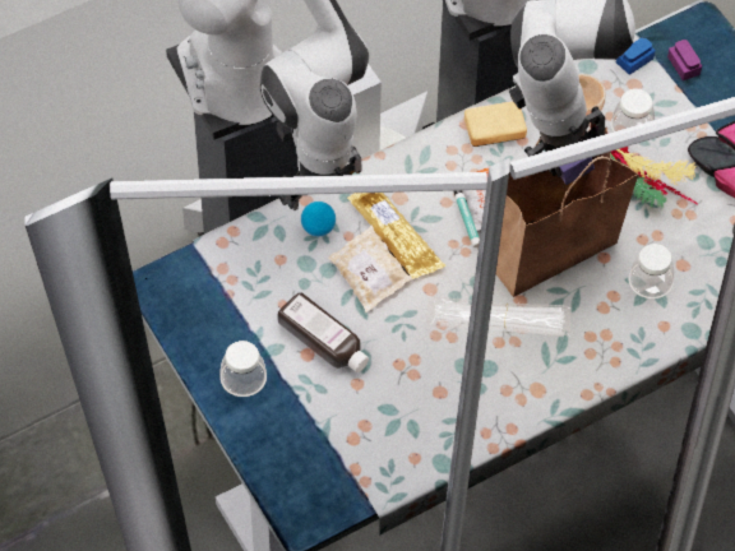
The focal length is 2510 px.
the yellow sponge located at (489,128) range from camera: 4.35 m
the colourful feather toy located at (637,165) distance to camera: 4.29 m
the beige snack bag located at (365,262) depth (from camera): 4.19 m
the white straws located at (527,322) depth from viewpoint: 4.14 m
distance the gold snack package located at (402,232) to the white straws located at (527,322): 0.27 m
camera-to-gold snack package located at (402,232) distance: 4.23 m
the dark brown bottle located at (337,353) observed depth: 4.08 m
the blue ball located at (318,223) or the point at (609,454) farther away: the point at (609,454)
